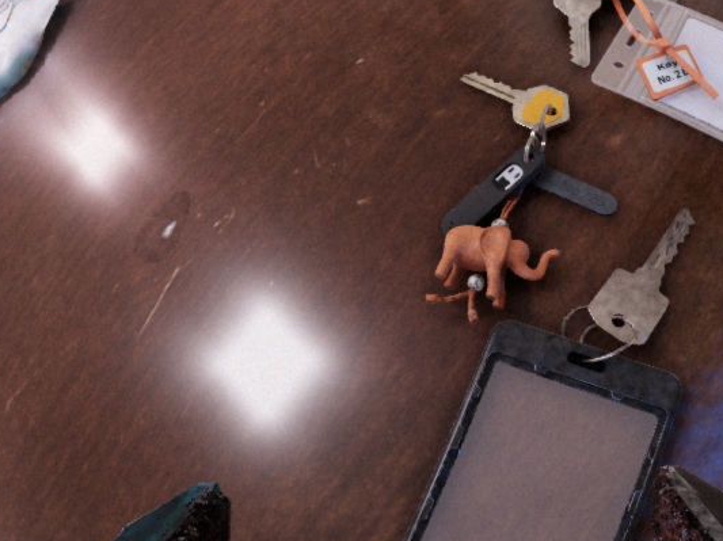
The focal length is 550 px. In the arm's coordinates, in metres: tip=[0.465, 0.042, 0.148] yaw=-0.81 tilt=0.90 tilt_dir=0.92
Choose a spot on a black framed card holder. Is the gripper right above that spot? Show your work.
Black framed card holder: at (520, 518)
Spot straight below the gripper: (491, 493)
Gap right in the picture: about 0.009 m
Gap up in the picture: about -0.008 m
Picture right, in the arm's axes = (cos(yaw), sin(yaw)) = (cos(-0.81), sin(-0.81)) = (0.689, -0.724)
Picture up, in the arm's axes = (-sin(yaw), cos(yaw)) = (0.724, 0.689)
Move = gap right * picture right + gap up * picture up = 0.009 * (0.689, -0.724) + (-0.008) * (0.724, 0.689) = (0.000, -0.012) m
Target = tip + move = (0.465, 0.042) + (0.000, -0.012) = (0.465, 0.030) m
Distance to move = sqrt(0.000^2 + (-0.012)^2) = 0.012 m
Lined up (within 0.02 m)? 0.012 < 0.02, so yes
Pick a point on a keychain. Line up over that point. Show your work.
Keychain: at (532, 103)
Spot straight below the gripper: (491, 493)
Gap right in the picture: about 0.023 m
Gap up in the picture: about 0.147 m
Picture right, in the arm's axes = (cos(yaw), sin(yaw)) = (cos(-0.81), sin(-0.81)) = (0.689, -0.724)
Picture up, in the arm's axes = (-sin(yaw), cos(yaw)) = (0.724, 0.689)
Move = gap right * picture right + gap up * picture up = 0.023 * (0.689, -0.724) + 0.147 * (0.724, 0.689) = (0.122, 0.085) m
Target = tip + move = (0.465, 0.042) + (0.122, 0.085) = (0.587, 0.127) m
Distance to move = sqrt(0.122^2 + 0.085^2) = 0.149 m
Lined up already (within 0.02 m)? 0.149 >= 0.02, so no
